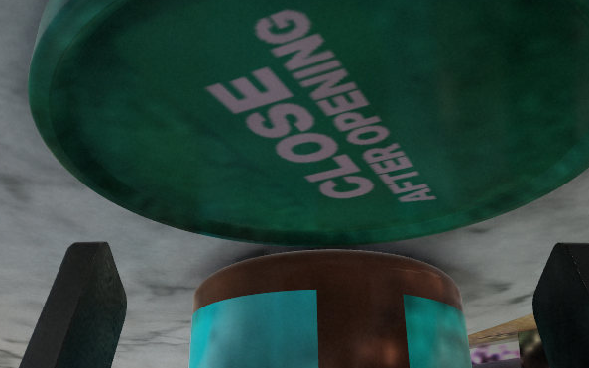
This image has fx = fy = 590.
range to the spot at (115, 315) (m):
0.116
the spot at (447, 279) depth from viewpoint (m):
0.159
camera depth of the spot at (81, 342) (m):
0.099
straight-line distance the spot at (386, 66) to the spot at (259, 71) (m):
0.016
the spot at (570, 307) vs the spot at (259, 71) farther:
spot at (570, 307)
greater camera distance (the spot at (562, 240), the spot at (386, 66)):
spot at (562, 240)
